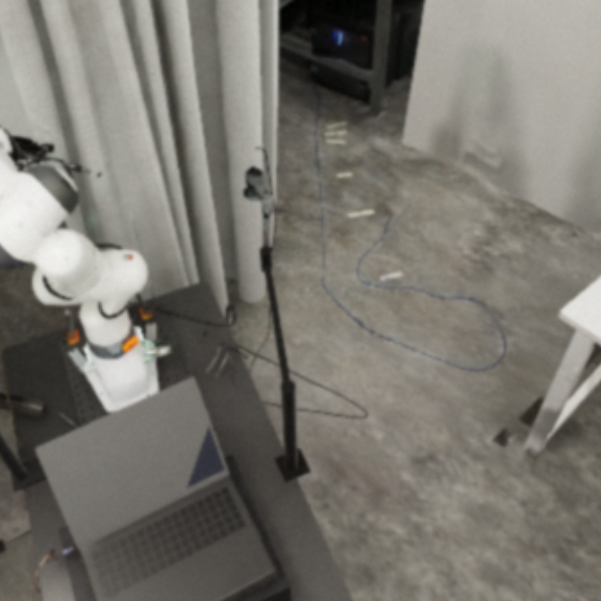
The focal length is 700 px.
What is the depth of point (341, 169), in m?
3.511
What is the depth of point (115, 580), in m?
1.366
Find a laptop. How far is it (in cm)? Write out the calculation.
Position in the image: (191, 555)
Edges: (79, 552), (232, 484)
Span in pixels = √((232 − 79)² + (552 − 484)²) = 167 px
True span ≈ 33.6 cm
Distance = focal length × true span ÷ span in pixels = 700 × 33.6 ÷ 167 = 140.8 cm
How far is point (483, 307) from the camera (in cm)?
287.8
